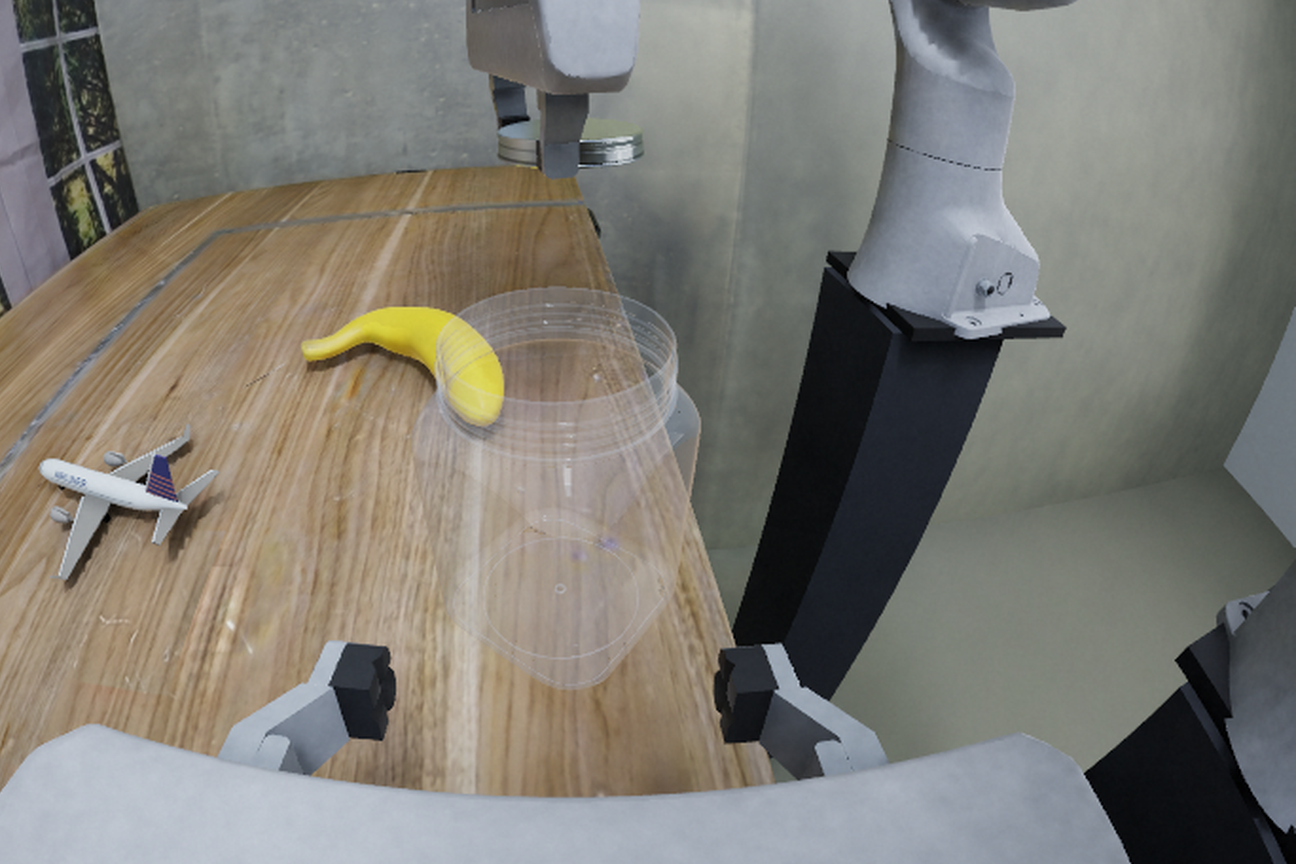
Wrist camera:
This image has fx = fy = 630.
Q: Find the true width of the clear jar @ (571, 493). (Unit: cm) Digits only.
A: 10.0
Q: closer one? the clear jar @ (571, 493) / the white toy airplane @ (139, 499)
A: clear jar
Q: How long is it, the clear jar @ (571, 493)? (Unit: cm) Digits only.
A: 14.7
